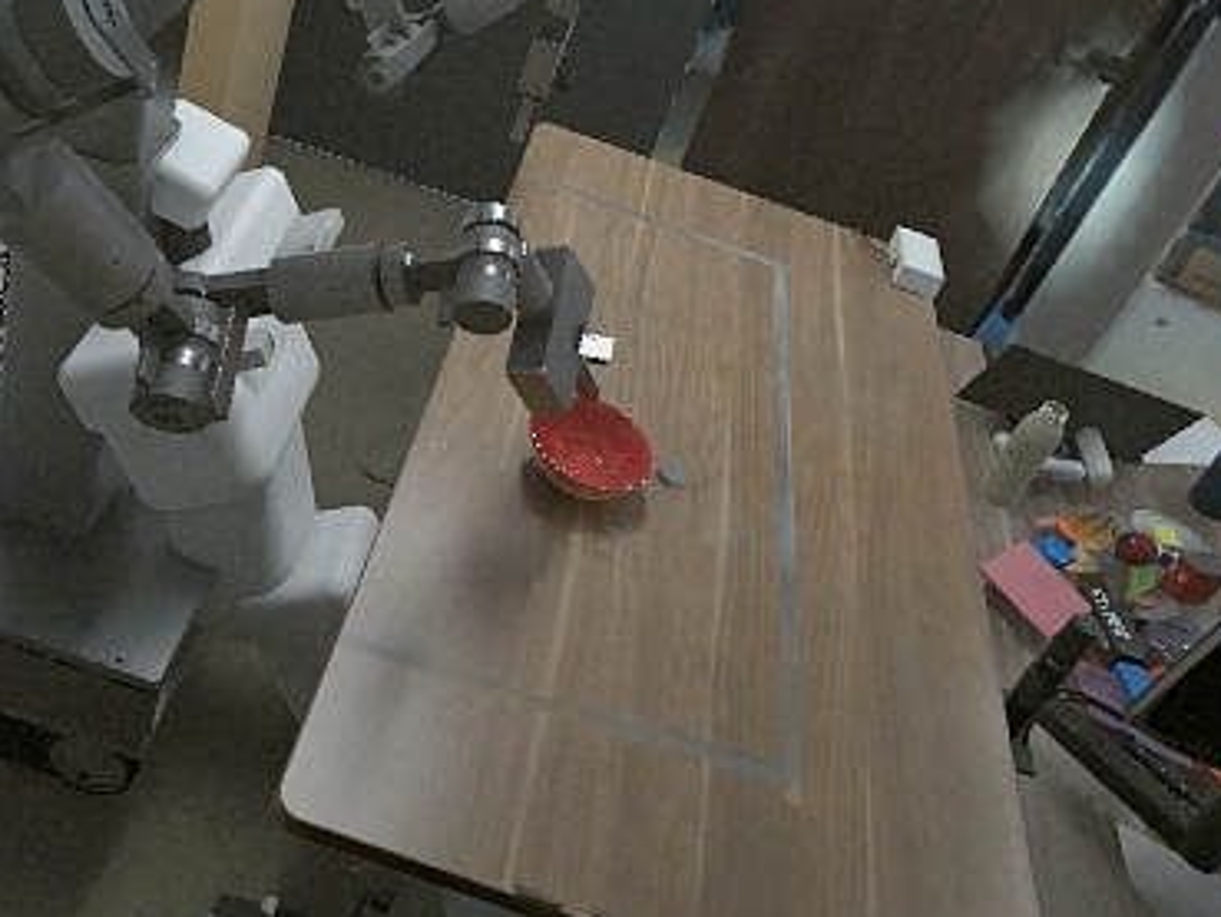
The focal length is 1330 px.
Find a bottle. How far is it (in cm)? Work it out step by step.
Pixel: (1010, 484)
Endpoints: (989, 501), (1060, 404)
Apparent size = √((1060 - 989)² + (501 - 404)²) = 120 px
True size ≈ 18.3 cm
Depth = focal length · true size / apparent size = 1330 · 18.3 / 120 = 202.8 cm
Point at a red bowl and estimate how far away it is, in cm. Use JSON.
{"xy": [567, 451], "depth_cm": 165.7}
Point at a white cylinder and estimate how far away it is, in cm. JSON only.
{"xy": [1067, 471], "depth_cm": 208.4}
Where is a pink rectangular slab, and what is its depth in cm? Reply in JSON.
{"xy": [1007, 574], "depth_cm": 185.1}
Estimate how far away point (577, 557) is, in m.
1.522
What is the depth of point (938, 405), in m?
1.992
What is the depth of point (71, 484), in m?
1.862
